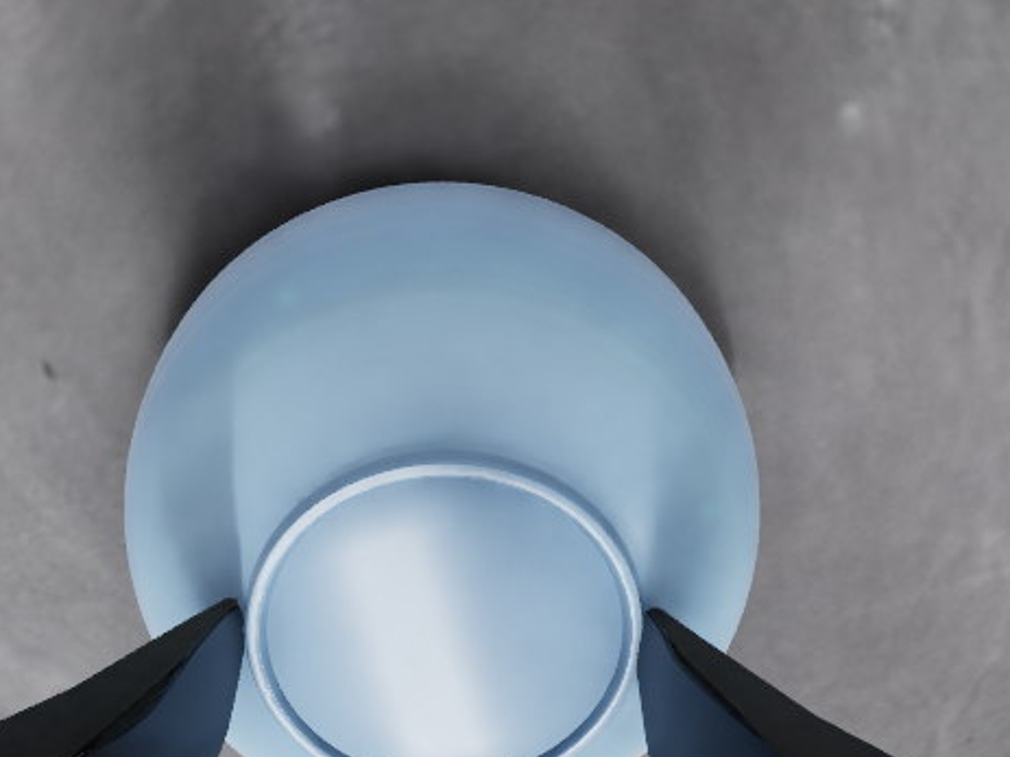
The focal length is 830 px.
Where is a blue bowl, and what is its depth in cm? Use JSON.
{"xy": [439, 352], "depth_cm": 11.6}
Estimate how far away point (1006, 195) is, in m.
0.156
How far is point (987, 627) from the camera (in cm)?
20.1
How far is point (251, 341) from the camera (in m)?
0.124
